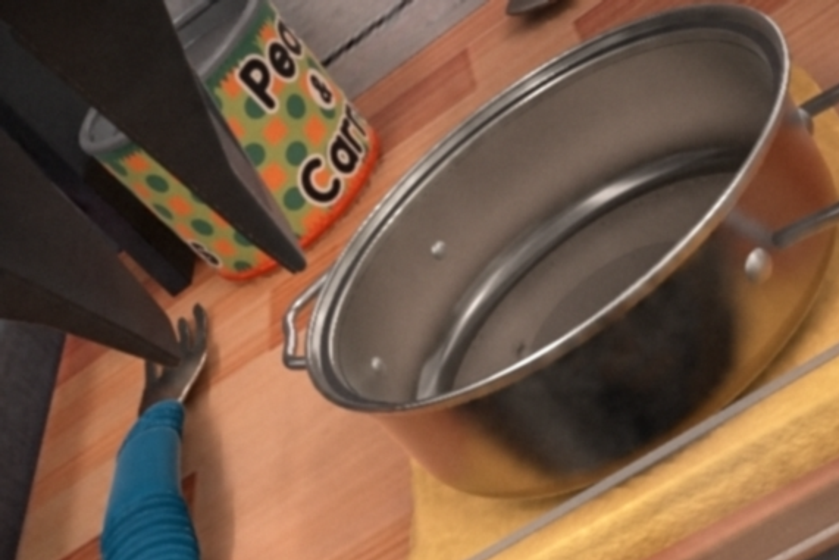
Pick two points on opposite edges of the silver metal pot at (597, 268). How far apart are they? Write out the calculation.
Actual size ≈ 9.4 cm
Edge pixels: (418, 462), (784, 37)
Size in the image = sqrt((784 - 418)^2 + (462 - 37)^2) = 561 px
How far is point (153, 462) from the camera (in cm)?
32.1
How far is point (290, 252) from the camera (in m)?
0.229
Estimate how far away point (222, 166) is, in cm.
20.8
